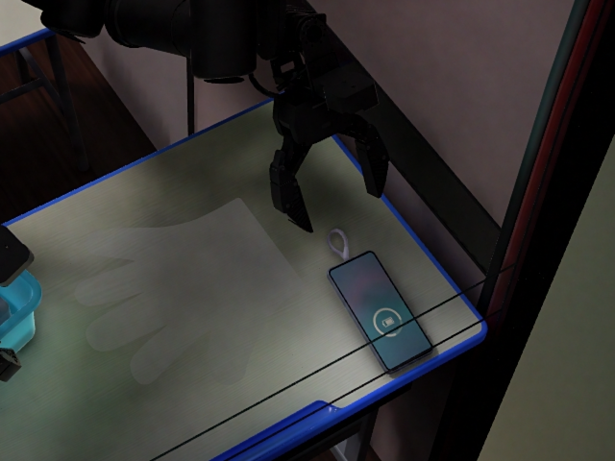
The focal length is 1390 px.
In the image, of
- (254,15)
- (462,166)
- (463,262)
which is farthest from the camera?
(463,262)

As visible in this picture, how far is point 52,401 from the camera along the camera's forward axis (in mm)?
1690

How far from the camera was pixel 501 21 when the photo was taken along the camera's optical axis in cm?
145.9

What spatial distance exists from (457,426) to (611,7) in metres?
0.93

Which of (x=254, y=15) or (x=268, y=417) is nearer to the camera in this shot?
(x=254, y=15)

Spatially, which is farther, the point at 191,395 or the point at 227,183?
the point at 227,183

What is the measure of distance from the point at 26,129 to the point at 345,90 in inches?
53.82

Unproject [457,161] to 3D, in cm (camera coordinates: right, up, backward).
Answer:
(18.2, 8.3, -168.7)

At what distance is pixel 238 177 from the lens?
188.7 centimetres

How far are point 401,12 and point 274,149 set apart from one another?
35.0 cm

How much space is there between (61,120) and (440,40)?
4.504ft

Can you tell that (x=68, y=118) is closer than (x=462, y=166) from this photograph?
No

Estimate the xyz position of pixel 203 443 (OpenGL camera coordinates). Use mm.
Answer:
(-125, -256, -1675)

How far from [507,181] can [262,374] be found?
392mm

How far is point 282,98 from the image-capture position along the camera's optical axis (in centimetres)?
164.5

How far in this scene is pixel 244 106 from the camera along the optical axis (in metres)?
2.23

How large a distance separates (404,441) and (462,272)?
573mm

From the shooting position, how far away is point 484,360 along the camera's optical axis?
184.6cm

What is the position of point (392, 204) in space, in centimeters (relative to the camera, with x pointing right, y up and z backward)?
(11.7, 3.6, -191.0)

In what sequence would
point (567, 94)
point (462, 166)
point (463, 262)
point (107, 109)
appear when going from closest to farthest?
point (567, 94), point (462, 166), point (463, 262), point (107, 109)

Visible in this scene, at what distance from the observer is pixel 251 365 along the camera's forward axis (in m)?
1.74

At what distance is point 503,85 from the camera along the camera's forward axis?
1515 millimetres

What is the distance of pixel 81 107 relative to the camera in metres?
2.82
